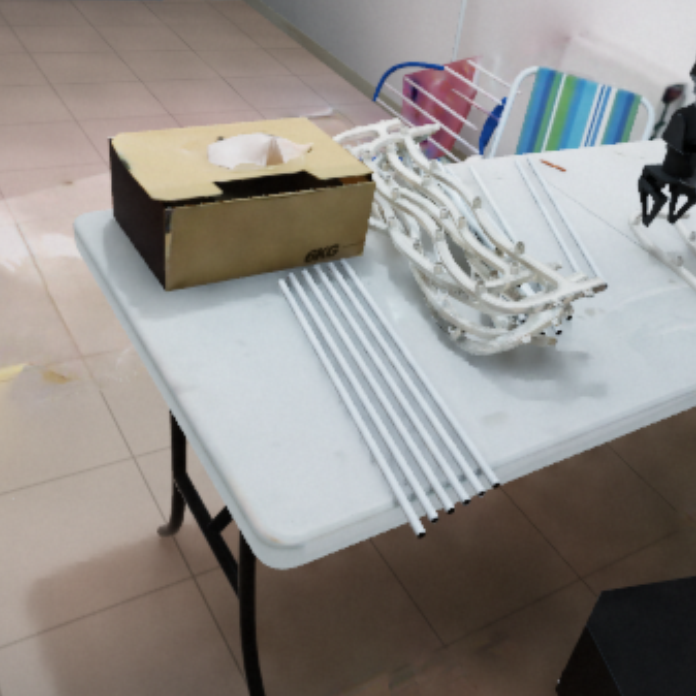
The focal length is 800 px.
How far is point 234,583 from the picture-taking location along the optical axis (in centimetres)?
129.2

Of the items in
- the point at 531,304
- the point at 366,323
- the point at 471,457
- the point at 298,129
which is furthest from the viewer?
the point at 298,129

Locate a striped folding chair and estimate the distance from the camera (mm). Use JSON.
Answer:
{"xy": [599, 118], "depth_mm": 2257}

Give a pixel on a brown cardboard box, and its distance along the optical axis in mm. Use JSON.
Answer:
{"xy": [217, 257], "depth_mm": 1166}

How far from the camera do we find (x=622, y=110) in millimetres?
2242

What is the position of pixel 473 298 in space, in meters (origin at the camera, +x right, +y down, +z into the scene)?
(0.170, -0.067, 1.074)

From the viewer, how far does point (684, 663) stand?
4.223ft

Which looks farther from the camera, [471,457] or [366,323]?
[366,323]

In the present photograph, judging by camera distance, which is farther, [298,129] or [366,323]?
[298,129]

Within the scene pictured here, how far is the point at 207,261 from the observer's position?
3.812 feet

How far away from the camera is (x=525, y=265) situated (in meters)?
1.113

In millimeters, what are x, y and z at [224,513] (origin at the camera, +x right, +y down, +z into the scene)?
(-205, 277, 1365)

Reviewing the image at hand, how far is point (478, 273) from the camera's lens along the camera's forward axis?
119.8 centimetres

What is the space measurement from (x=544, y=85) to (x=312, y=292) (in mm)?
1404

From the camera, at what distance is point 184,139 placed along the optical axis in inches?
48.42

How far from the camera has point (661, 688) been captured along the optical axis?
4.091 ft

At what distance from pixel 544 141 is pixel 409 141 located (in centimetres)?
99.6

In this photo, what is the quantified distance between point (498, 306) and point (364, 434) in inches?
9.88

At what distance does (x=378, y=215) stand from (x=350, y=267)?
176 millimetres
